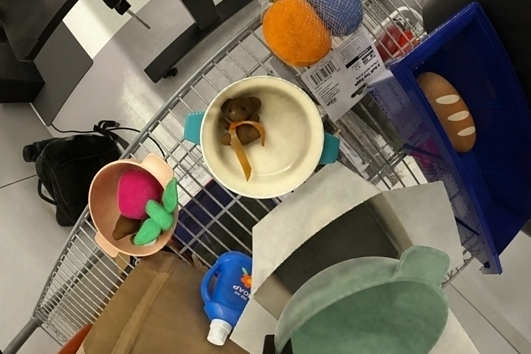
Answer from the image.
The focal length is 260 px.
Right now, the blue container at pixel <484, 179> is 40cm from the gripper tips.
